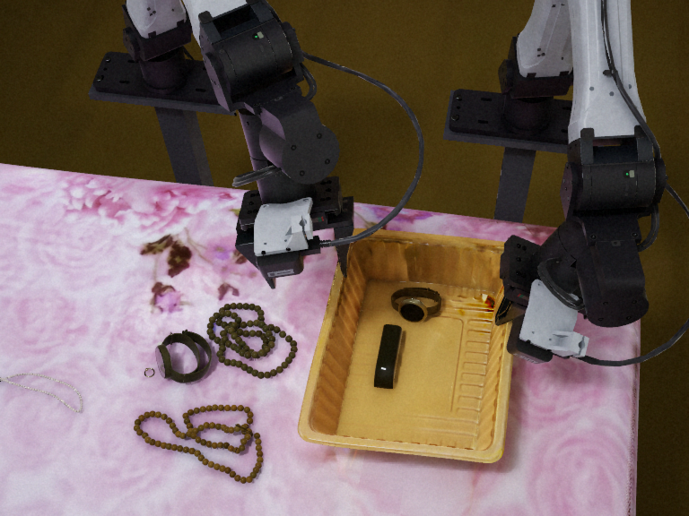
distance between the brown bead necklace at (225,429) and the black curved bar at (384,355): 20 centimeters
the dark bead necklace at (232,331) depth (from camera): 117 centimeters
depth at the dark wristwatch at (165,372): 113 centimeters
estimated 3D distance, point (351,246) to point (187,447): 30 centimeters
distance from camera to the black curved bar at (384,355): 112 centimeters
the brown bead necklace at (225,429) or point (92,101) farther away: point (92,101)
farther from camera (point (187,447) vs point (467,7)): point (467,7)
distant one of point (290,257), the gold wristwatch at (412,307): the gold wristwatch at (412,307)
